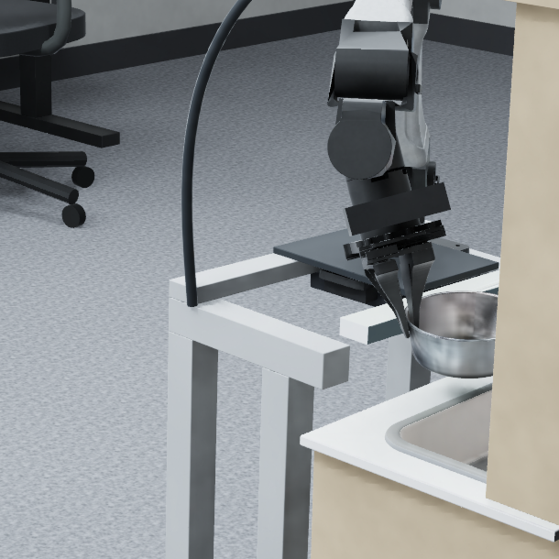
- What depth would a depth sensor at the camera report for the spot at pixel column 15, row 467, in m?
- 3.20 metres
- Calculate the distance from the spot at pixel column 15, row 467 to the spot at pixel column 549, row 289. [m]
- 1.85 metres
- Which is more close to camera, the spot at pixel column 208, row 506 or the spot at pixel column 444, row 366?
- The spot at pixel column 444, row 366
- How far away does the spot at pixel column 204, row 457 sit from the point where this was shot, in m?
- 2.12 metres
